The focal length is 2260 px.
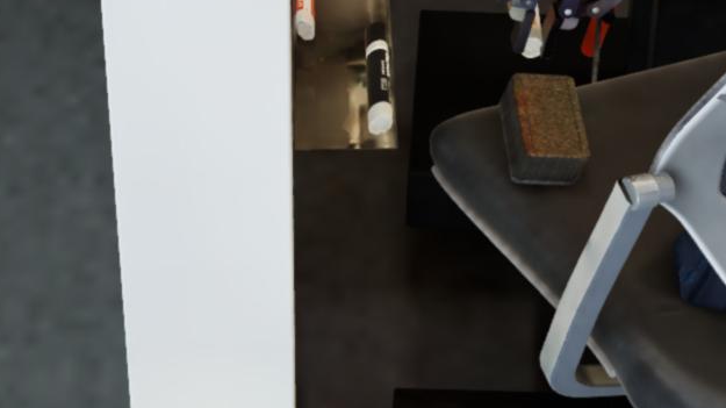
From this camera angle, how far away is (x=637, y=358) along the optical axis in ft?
5.407

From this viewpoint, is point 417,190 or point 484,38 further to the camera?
point 484,38

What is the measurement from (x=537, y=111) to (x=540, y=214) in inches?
4.23

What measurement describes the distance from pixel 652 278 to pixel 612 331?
0.067 metres

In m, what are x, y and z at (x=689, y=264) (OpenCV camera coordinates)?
(0.246, 0.045, 1.701)

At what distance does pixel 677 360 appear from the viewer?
64.74 inches

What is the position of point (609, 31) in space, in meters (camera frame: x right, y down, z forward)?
(0.324, -0.226, 2.971)

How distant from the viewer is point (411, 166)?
8.998 ft

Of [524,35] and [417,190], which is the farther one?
[417,190]

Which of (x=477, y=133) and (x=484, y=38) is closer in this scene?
(x=477, y=133)

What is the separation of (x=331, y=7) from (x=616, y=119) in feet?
0.929

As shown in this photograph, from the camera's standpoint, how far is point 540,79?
1883mm

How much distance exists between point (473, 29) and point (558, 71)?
140mm

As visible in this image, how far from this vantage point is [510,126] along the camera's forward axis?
6.058 ft

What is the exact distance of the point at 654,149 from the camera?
6.112 ft

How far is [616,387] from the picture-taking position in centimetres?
173.6

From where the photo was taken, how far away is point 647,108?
6.267 ft
